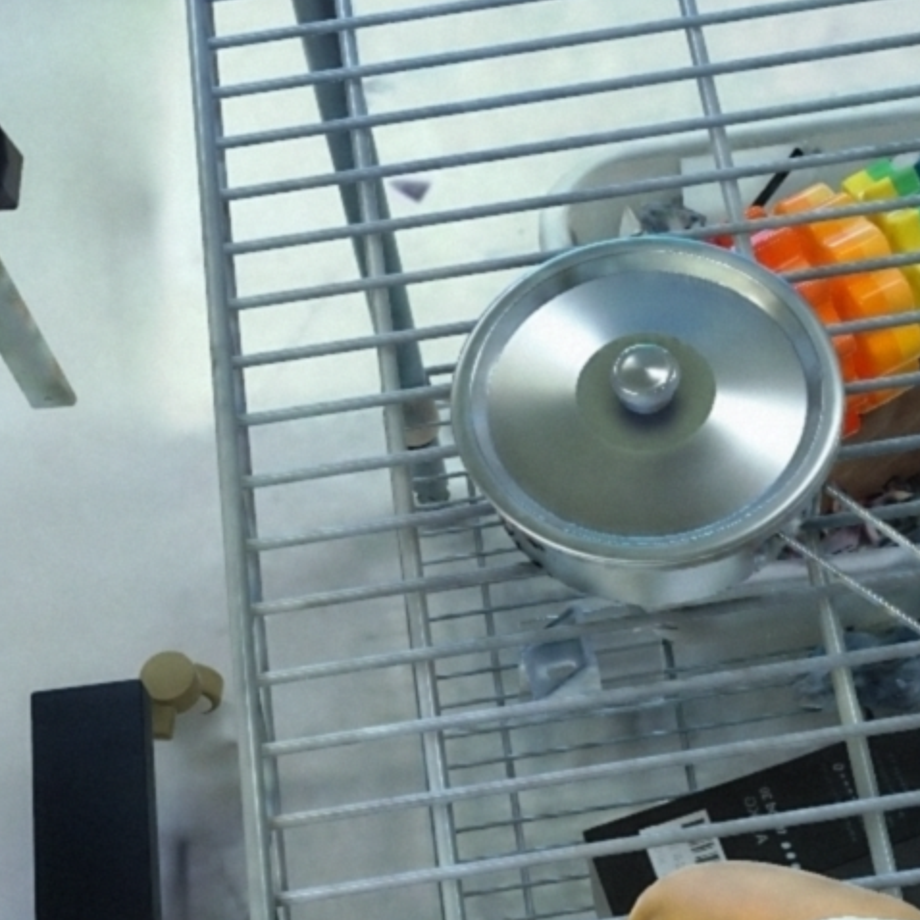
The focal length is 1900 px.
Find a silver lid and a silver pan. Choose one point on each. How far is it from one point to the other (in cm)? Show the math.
Silver lid: at (607, 391), depth: about 47.4 cm
Silver pan: at (693, 578), depth: about 46.8 cm
Offset across the image: about 5.2 cm
Depth offset = 47.4 - 46.8 = 0.6 cm
Straight-line distance = sqrt(offset across the image^2 + depth offset^2) = sqrt(5.2^2 + 0.6^2) = 5.2 cm
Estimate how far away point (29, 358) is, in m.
0.70
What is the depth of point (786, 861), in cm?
95.7
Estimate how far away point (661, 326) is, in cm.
48.2
